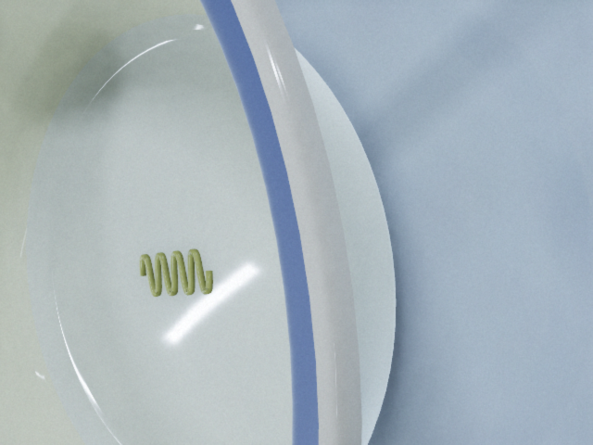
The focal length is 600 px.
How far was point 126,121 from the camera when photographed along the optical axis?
0.33 meters

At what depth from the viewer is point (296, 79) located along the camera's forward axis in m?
0.11

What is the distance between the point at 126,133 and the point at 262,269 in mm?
118

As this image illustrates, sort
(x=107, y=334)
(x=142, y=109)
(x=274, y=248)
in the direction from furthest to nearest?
(x=107, y=334), (x=142, y=109), (x=274, y=248)

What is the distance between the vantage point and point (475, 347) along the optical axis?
0.23m

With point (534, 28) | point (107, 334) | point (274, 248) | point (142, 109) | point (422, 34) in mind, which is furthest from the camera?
point (107, 334)

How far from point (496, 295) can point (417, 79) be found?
8.7 centimetres

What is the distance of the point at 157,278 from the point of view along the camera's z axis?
12.64 inches

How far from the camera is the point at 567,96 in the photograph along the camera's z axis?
0.668ft

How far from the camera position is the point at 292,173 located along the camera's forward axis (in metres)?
0.11

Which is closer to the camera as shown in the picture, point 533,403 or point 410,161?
point 533,403

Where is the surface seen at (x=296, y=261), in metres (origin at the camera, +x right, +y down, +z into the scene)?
(0.000, 0.007, 0.111)

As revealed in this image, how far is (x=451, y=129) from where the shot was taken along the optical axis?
0.748 feet

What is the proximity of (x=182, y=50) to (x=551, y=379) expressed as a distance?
0.22 metres

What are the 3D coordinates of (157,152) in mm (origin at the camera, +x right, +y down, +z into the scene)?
(-74, -37, 319)

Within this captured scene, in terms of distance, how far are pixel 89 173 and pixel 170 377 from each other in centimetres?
12.8

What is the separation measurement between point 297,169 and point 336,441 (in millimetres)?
49

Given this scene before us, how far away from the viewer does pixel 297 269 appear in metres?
0.11

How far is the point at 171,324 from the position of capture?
1.048 feet

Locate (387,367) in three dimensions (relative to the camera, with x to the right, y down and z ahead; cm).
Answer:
(3.3, 5.3, 22.0)

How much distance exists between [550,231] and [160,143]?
0.648 ft

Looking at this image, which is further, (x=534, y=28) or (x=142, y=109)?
(x=142, y=109)

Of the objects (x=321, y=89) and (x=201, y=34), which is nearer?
(x=321, y=89)
